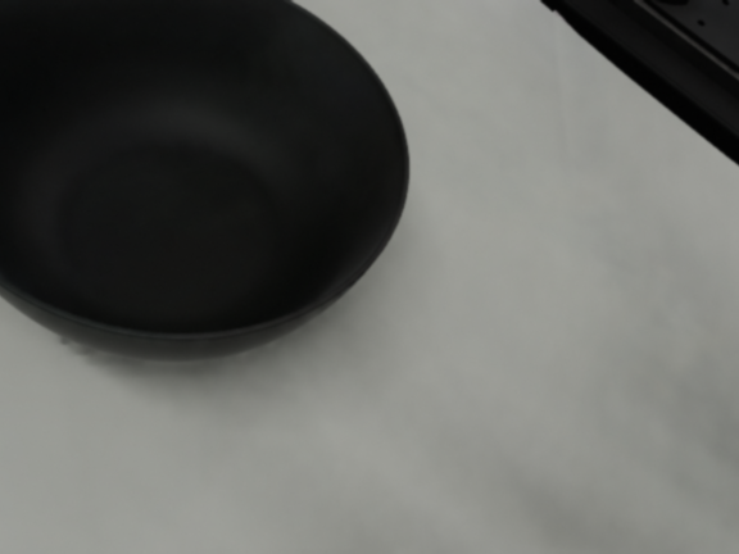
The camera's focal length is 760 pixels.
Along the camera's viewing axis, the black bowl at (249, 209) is 33 cm out.
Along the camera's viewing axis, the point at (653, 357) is 35 cm out.
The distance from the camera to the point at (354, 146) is 32 cm.
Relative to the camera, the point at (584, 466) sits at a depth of 31 cm.
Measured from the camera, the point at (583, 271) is 36 cm away.
